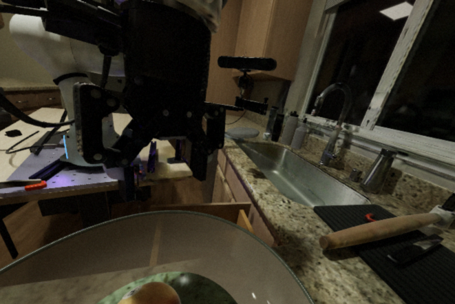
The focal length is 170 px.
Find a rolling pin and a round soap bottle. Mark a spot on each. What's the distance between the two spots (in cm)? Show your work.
Rolling pin: pixel (394, 229), depth ≈ 40.2 cm
Round soap bottle: pixel (294, 143), depth ≈ 118.6 cm
Gap in the image plane ≈ 30.7 cm
Depth gap = 118.6 − 40.2 = 78.4 cm
Distance = √(gap in the image plane² + depth gap²) = √(30.7² + 78.4²) = 84.2 cm
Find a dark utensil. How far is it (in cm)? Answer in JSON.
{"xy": [396, 260], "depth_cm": 34.0}
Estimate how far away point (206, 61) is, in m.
0.16
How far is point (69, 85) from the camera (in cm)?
45.7
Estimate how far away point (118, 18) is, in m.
0.13
